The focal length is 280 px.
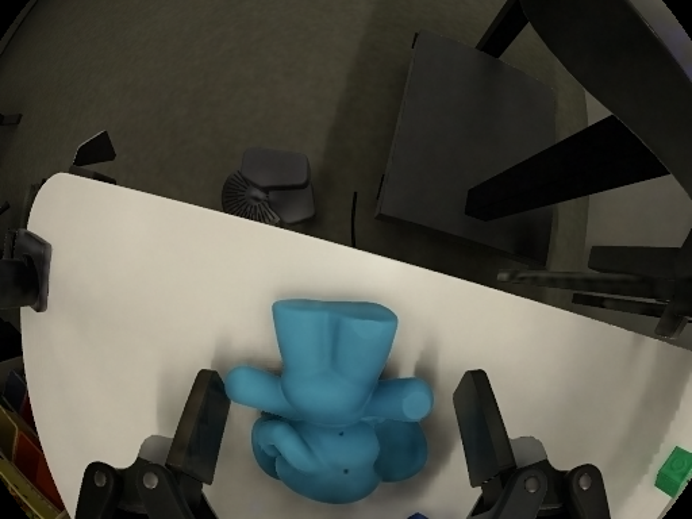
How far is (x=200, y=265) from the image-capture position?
113 millimetres

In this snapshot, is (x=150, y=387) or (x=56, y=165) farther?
(x=56, y=165)

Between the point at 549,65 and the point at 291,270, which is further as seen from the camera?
the point at 549,65

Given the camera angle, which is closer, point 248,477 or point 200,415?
point 200,415

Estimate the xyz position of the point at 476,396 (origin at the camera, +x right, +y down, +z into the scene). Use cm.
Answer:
(4.1, 4.3, 7.5)

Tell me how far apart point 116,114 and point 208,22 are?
22.55 inches

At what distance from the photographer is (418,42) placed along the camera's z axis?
0.670 metres

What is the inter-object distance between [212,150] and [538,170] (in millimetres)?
929

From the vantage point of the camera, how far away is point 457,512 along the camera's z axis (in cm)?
11.8

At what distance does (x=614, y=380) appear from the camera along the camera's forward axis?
0.123m

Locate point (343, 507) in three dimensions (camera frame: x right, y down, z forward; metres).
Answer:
(-0.001, 0.139, 0.115)

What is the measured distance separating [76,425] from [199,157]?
922 millimetres

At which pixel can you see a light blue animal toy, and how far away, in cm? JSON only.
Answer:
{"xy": [337, 388], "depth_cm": 8.7}

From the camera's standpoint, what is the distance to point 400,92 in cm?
86.4

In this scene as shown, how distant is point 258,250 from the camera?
114 millimetres

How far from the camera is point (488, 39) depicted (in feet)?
2.042

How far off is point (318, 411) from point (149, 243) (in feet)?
0.349

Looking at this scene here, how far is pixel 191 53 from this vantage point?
832mm
